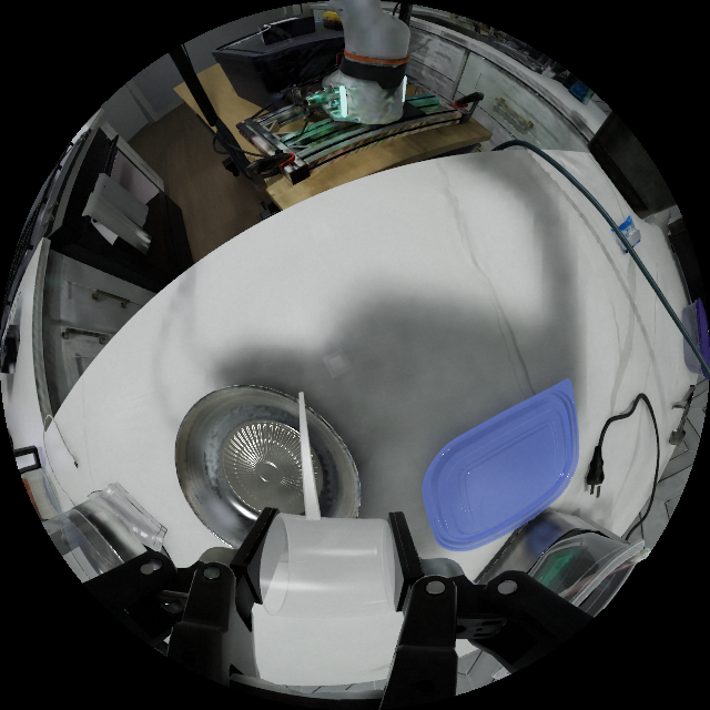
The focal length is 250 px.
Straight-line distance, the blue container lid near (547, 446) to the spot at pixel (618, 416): 13.4 centimetres.
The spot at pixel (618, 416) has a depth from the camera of 15.4 centimetres.
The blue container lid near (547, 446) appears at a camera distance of 15.2 centimetres.
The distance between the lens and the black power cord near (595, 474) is 14.4 centimetres.
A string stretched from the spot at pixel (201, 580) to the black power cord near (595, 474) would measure 31.7 centimetres.
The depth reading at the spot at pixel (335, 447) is 14.9 centimetres.
